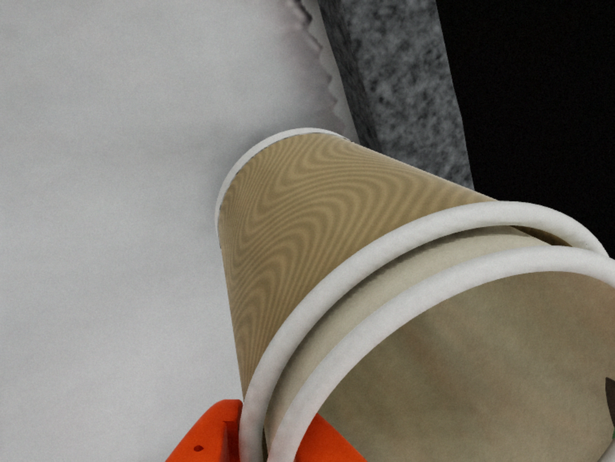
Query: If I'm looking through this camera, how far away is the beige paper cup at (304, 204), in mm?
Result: The camera is 133 mm from the beige paper cup at (304, 204).
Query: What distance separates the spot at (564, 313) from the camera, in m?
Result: Close to 0.137 m.
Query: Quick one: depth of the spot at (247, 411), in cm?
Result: Depth: 10.7 cm.
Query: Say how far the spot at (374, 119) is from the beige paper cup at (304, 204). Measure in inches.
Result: 3.0 in or so.
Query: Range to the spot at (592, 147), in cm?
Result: Around 130.8 cm.
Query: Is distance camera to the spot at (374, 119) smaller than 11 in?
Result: yes
